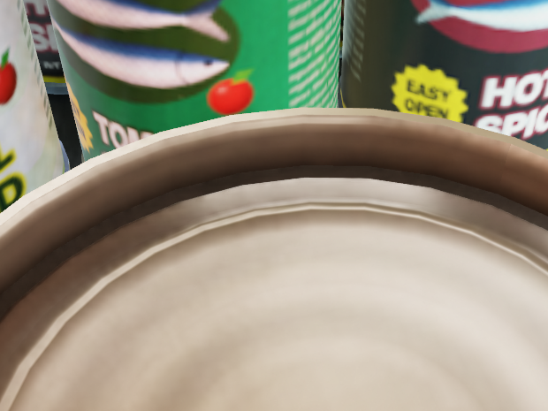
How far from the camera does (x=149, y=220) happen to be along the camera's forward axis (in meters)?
0.062

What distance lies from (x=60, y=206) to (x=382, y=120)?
2.3 centimetres

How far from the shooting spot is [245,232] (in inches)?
2.39

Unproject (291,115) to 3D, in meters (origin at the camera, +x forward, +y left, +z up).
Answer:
(0.064, -0.001, 0.006)

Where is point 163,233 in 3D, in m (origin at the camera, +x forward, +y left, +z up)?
(0.061, 0.007, -0.002)

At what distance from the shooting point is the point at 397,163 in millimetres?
66

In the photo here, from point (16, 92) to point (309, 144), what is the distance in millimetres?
102

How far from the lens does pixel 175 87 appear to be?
14.6 centimetres

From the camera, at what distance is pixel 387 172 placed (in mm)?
66

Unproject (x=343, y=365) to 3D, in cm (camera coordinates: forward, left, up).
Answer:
(5.4, -0.4, -1.0)

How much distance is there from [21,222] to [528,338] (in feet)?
0.107

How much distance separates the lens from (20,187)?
0.539 feet

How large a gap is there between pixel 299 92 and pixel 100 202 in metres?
0.097

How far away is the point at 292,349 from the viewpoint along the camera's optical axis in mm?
55

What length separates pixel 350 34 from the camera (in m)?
0.180

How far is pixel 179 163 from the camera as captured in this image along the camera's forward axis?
0.209 ft

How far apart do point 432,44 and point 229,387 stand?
120mm
